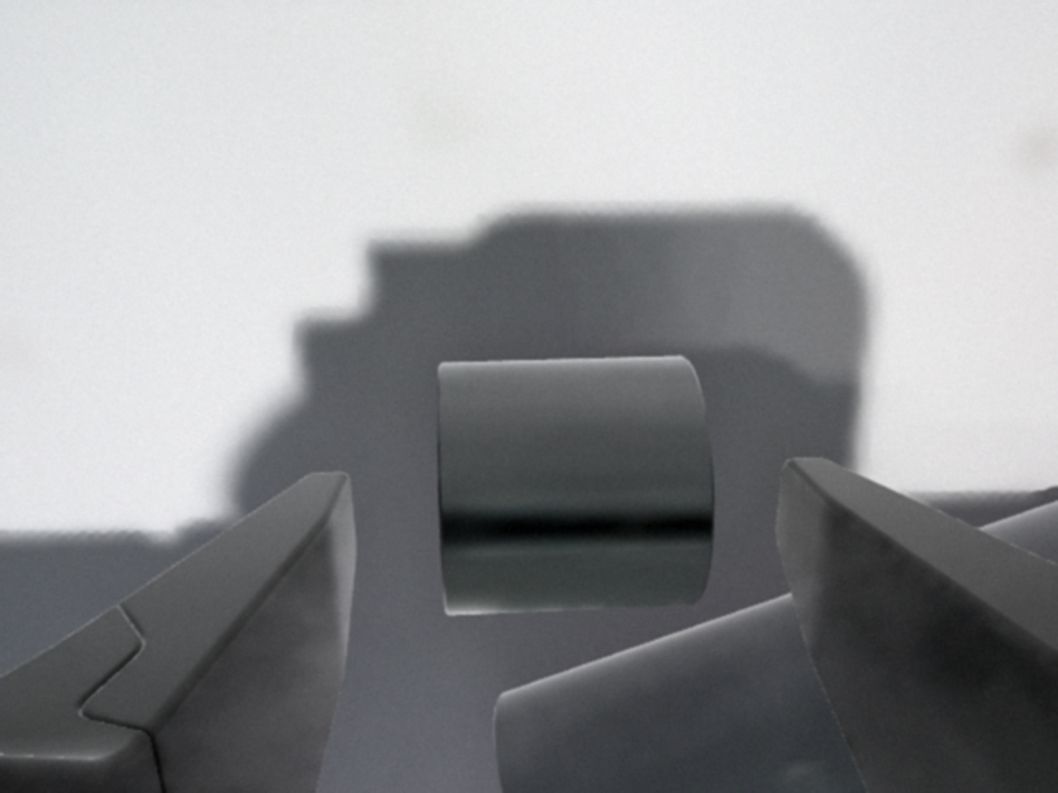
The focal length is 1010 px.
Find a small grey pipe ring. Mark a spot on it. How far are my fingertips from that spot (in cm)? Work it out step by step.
Where the fingertips would meet: at (567, 510), depth ~ 11.2 cm
Small grey pipe ring: at (607, 461), depth ~ 10.3 cm
Forward = object depth - fingertip depth = 10.3 - 11.2 = -0.9 cm
Right of the fingertips ~ 0.4 cm
Down from the fingertips ~ -0.6 cm
Total distance = sqrt(forward**2 + right**2 + down**2) = sqrt((-0.9)**2 + 0.4**2 + (-0.6)**2) = 1.2 cm
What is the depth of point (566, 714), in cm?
12.6
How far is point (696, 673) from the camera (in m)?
0.123
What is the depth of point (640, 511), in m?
0.103
